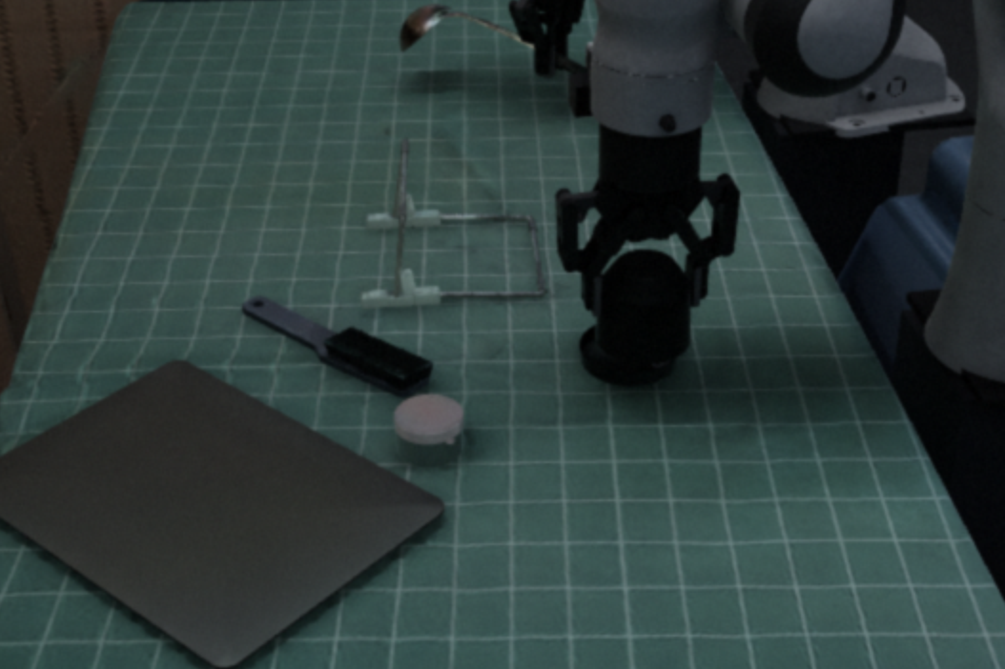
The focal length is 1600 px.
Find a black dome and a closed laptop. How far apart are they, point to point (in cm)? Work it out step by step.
Black dome: at (656, 288), depth ≈ 121.1 cm
Closed laptop: at (123, 513), depth ≈ 114.1 cm
Difference in the image plane ≈ 41.8 cm
Depth difference = 121.1 − 114.1 = 7.0 cm
Distance = √(difference in the image plane² + depth difference²) = √(41.8² + 7.0²) = 42.4 cm
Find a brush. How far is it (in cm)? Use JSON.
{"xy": [330, 349], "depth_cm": 131.7}
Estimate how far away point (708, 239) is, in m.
1.234
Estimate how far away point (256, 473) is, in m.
1.177
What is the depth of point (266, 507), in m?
1.143
